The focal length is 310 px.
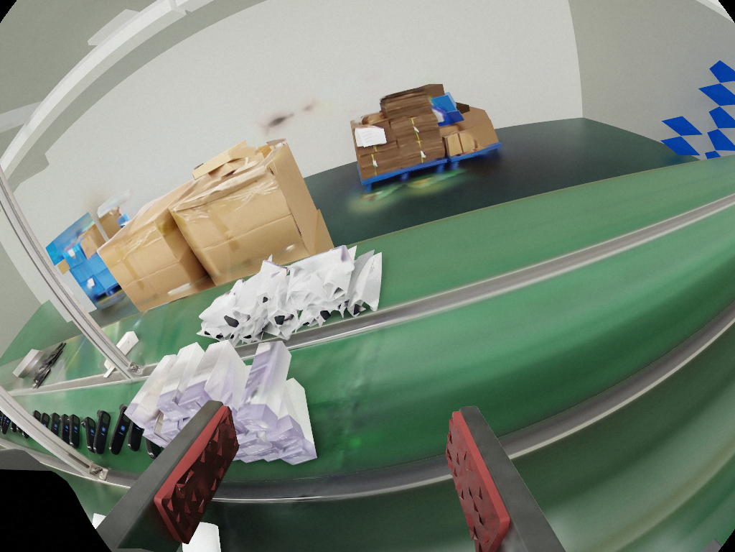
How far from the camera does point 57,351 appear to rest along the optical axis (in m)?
1.034

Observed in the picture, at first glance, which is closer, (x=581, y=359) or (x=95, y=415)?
(x=581, y=359)

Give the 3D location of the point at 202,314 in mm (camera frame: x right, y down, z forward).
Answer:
(-463, 107, 771)

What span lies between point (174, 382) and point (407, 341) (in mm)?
464

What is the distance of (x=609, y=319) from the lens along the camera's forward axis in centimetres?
49.6

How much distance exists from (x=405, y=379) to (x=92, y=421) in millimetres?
957

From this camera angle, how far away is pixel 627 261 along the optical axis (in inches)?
23.18

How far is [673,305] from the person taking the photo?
444 millimetres

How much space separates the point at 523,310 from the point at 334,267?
0.447 meters

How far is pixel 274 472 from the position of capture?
17.86 inches

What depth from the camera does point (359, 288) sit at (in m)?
0.733

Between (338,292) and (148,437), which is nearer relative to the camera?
(148,437)

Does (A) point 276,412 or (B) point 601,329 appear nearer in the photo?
(A) point 276,412

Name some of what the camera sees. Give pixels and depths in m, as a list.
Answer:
- product box [215, 366]: 0.473 m

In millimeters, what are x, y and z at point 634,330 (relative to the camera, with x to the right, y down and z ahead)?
(541, 110, 452)

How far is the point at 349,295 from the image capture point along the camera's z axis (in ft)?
2.408

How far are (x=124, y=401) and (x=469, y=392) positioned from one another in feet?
3.109

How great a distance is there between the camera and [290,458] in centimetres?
44.3
